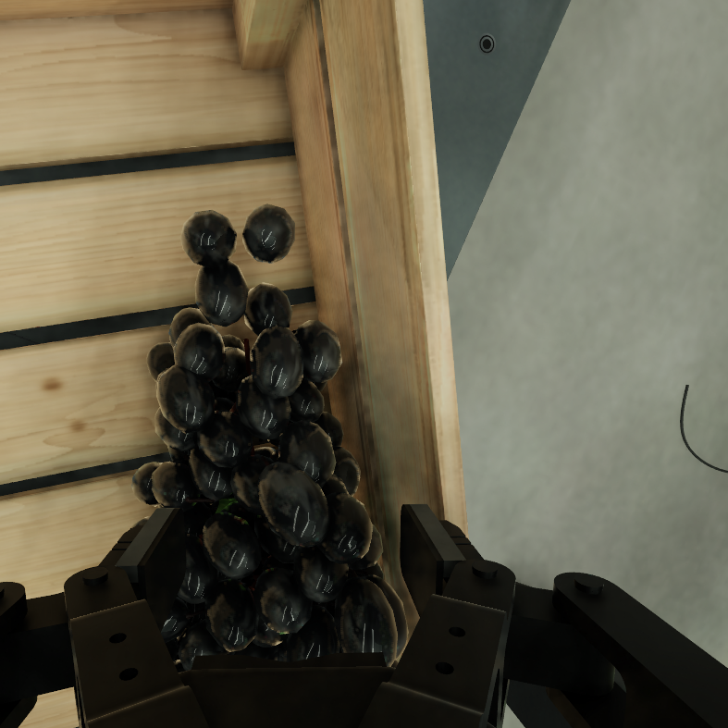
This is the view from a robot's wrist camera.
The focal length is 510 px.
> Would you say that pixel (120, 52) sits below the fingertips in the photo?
No.
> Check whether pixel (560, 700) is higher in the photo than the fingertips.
No.
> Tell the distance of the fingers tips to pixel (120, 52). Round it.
23 cm.
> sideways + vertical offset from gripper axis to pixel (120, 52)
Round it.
Left: 8 cm, up: 18 cm.
